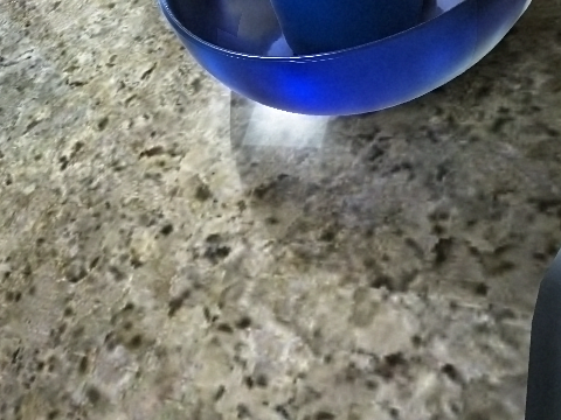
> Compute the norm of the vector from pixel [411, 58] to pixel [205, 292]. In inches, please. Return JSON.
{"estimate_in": 4.9}
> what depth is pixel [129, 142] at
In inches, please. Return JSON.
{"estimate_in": 11.8}
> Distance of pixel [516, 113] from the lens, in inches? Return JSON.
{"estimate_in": 9.3}
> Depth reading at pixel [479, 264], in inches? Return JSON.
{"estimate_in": 8.2}
